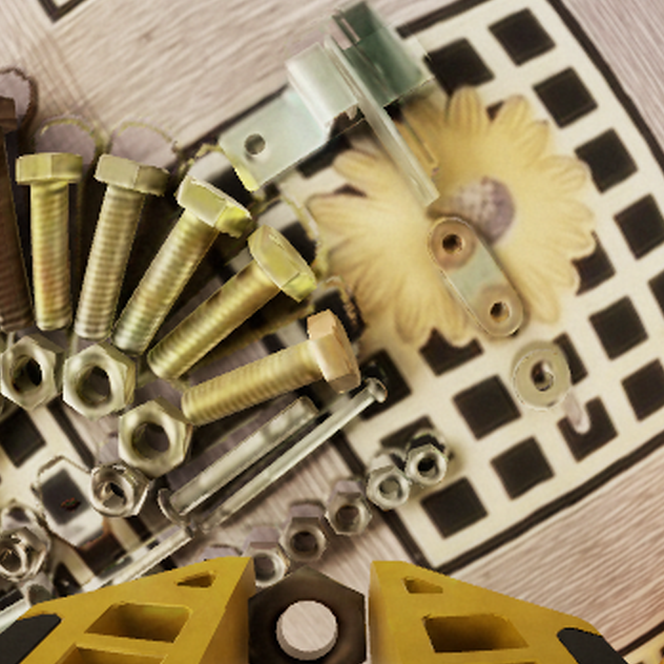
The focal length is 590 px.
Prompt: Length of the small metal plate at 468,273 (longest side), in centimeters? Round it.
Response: I'd say 3cm.

